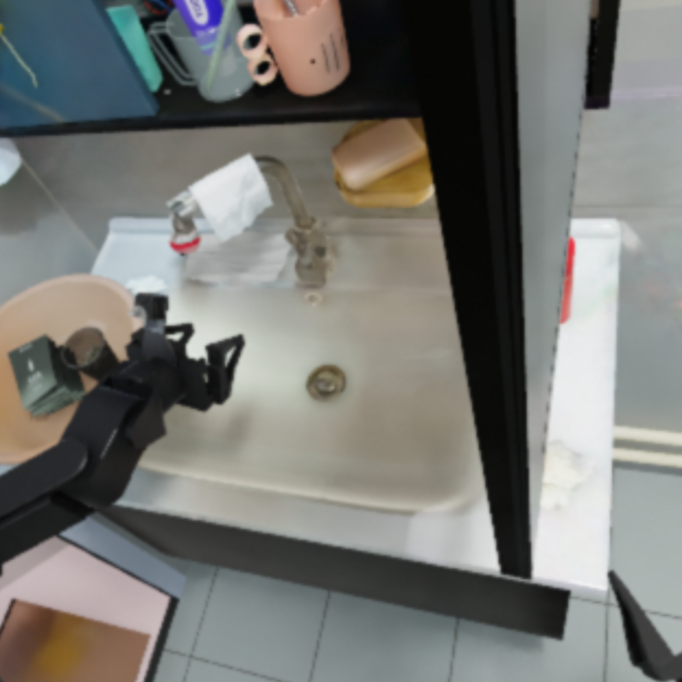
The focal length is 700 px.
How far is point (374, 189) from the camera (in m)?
0.880
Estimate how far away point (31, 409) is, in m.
1.015
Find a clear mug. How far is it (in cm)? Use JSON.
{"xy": [219, 71], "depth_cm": 75.8}
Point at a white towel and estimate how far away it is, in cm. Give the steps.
Pixel: (239, 204)
Opposite edges: (205, 214), (264, 181)
Size in pixels = sqrt((264 - 205)**2 + (214 - 181)**2) = 68 px
True size ~ 8.4 cm
Depth = focal length * true size / size in pixels = 700 * 8.4 / 68 = 86.5 cm
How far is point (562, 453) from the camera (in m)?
0.773
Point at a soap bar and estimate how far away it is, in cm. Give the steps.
Pixel: (385, 147)
Opposite edges: (339, 173), (417, 133)
Size in pixels = sqrt((417 - 339)**2 + (173 - 133)**2) = 88 px
True size ~ 10.3 cm
Depth = focal length * true size / size in pixels = 700 * 10.3 / 88 = 81.9 cm
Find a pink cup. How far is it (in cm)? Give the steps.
Pixel: (298, 46)
Opposite edges: (236, 43), (342, 24)
Size in pixels = sqrt((342 - 236)**2 + (43 - 24)**2) = 108 px
True size ~ 10.9 cm
Depth = focal length * true size / size in pixels = 700 * 10.9 / 108 = 70.6 cm
